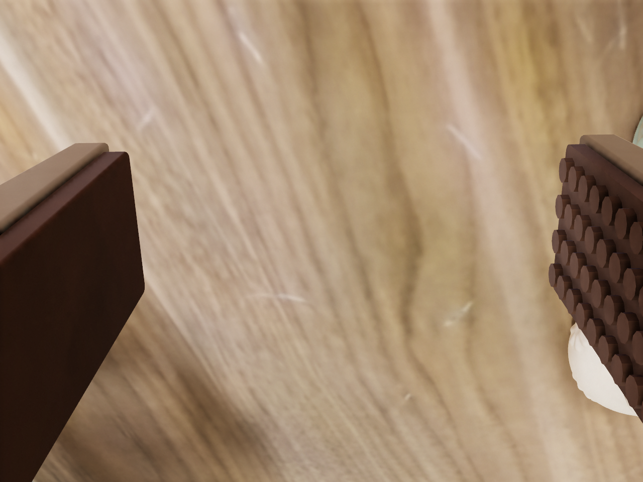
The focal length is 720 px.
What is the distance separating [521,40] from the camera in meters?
0.169

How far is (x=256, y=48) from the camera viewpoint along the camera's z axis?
17.6 cm

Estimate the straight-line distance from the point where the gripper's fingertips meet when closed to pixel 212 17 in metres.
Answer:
0.091

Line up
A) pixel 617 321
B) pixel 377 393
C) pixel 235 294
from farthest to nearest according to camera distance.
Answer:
pixel 377 393 → pixel 235 294 → pixel 617 321

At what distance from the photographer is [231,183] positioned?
202 millimetres

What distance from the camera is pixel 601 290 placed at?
77 millimetres

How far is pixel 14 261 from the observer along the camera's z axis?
2.37 inches

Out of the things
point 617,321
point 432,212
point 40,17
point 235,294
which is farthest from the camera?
point 235,294

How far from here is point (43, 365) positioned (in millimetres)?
66

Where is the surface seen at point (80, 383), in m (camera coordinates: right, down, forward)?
(-0.025, 0.015, 0.075)

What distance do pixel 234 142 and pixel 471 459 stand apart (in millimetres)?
159

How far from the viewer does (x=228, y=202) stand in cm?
20.6

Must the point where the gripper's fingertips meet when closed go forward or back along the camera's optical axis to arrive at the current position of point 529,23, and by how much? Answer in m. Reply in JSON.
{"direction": "forward", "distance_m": 0.066}

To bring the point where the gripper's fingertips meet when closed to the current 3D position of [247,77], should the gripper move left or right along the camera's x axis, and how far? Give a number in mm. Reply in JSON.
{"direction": "left", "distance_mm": 22}

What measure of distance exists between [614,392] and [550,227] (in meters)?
0.057

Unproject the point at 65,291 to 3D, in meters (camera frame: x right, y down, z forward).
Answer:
(-0.025, 0.005, 0.071)

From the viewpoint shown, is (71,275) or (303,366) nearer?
(71,275)

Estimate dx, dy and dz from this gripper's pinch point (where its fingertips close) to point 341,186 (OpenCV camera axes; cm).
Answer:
(0.3, -1.1, 9.9)

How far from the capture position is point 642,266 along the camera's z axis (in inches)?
2.72

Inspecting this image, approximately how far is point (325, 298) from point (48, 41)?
0.355 feet

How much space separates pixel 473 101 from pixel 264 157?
5.7cm

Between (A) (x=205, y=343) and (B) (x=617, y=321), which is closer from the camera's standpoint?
(B) (x=617, y=321)

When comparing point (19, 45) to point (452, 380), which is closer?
point (19, 45)

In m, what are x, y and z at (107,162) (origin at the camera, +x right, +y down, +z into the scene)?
(-0.026, -0.010, 0.087)

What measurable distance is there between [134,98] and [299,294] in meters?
0.079

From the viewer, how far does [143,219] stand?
8.38 inches

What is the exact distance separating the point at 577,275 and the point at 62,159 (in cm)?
6.3
